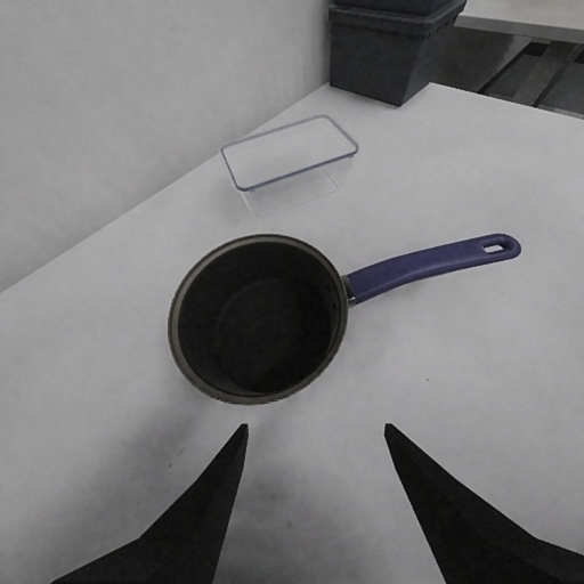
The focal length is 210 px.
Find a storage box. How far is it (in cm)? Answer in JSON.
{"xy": [384, 72], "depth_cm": 46.5}
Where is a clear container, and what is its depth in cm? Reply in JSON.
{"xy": [303, 197], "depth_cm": 35.9}
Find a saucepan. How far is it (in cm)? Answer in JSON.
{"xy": [295, 322], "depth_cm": 28.0}
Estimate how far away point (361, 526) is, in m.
0.19
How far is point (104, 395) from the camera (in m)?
0.26
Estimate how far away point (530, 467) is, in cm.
20.1
